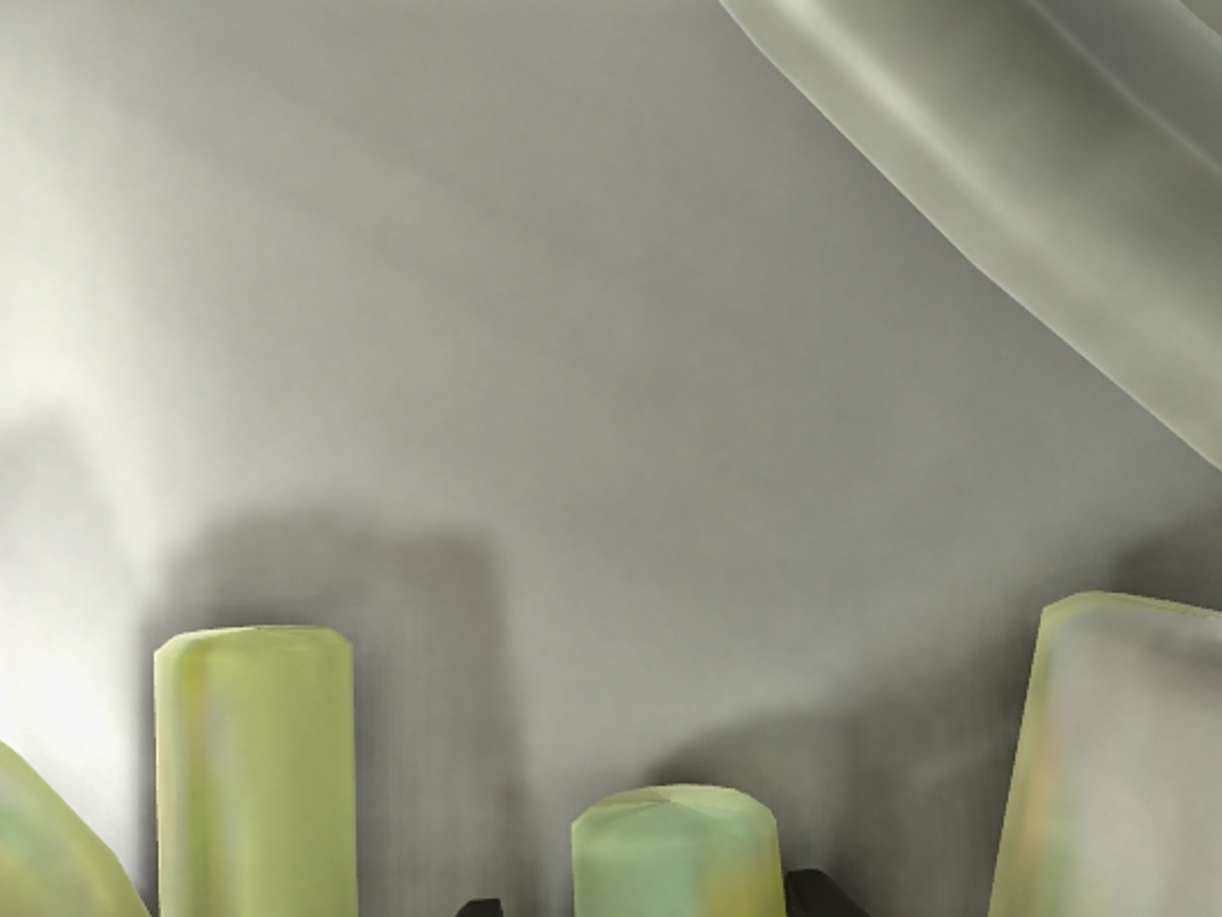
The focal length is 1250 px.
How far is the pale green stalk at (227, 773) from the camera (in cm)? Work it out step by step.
Physical size ~ 1.6 cm
Edges: (156, 775), (355, 771)
Size in the image = sqrt((355 - 156)**2 + (775 - 771)**2) = 199 px
Distance = focal length * physical size / size in the image = 1250 * 1.6 / 199 = 10.1 cm
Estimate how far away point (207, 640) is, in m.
0.102
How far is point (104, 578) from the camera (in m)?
0.121
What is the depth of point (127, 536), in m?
0.120
